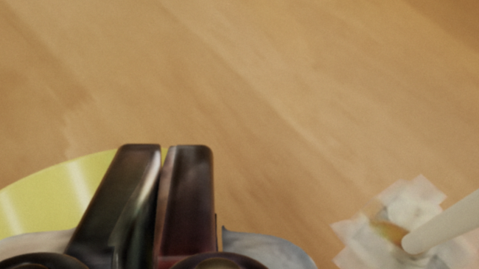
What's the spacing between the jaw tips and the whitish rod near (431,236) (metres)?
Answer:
Something like 0.089 m.
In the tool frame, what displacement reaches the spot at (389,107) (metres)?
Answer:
Shift 0.079 m right, 0.018 m down and 0.115 m forward.
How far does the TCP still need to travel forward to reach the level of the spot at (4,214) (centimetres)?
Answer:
About 3.6 cm along the axis.
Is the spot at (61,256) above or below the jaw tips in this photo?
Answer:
In the photo, the spot at (61,256) is below the jaw tips.
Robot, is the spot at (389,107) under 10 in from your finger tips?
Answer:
yes
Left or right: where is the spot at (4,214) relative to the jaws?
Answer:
Looks like left.
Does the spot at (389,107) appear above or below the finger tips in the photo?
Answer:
The spot at (389,107) appears above the finger tips in the photo.
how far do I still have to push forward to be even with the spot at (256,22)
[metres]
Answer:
It's 0.157 m.
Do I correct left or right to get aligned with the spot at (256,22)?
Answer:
Right, that's it.
